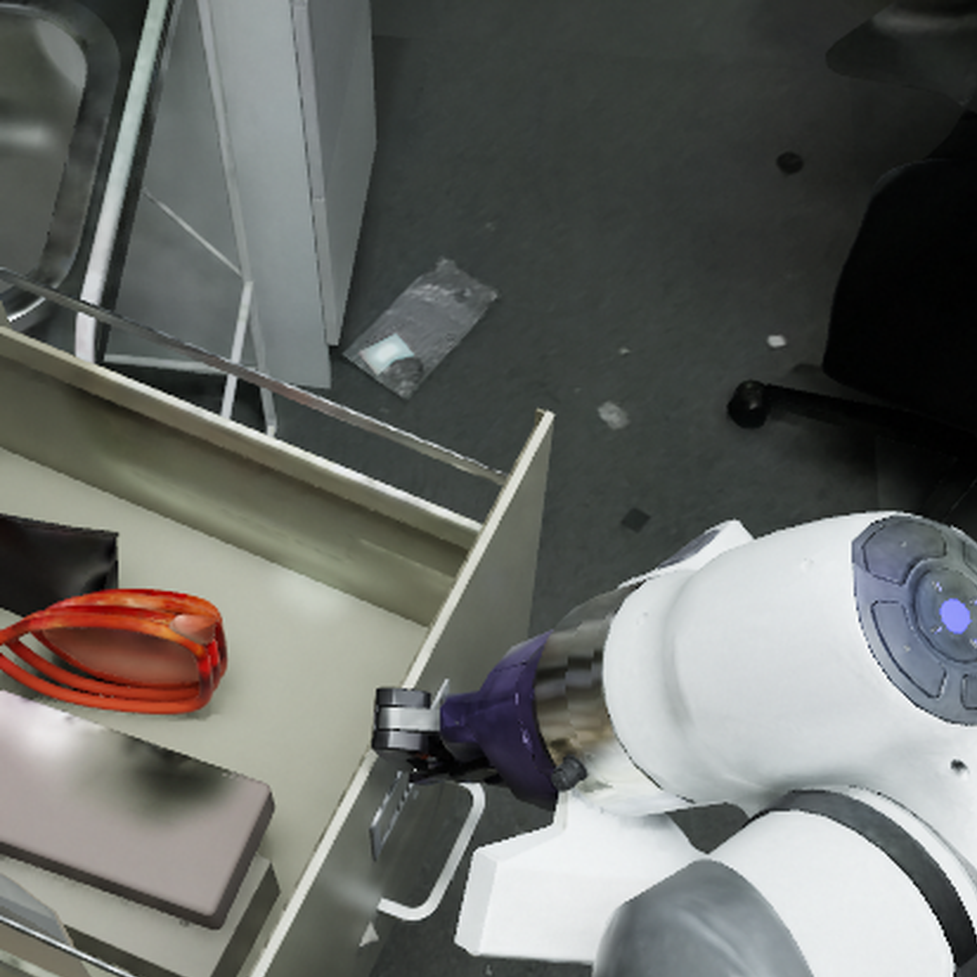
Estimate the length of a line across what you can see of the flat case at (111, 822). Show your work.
True span ~ 8.6 cm
Endpoints: (89, 886), (141, 739)
Span in pixels = sqrt((141 - 89)**2 + (886 - 739)**2) = 156 px
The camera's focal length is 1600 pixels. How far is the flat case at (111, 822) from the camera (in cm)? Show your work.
Distance = focal length * true span / span in pixels = 1600 * 8.6 / 156 = 88.2 cm
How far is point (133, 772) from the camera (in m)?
0.905
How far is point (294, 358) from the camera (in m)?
2.301
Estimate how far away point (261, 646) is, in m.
1.060
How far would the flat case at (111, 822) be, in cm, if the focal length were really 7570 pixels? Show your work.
Distance = focal length * true span / span in pixels = 7570 * 8.6 / 156 = 417.3 cm
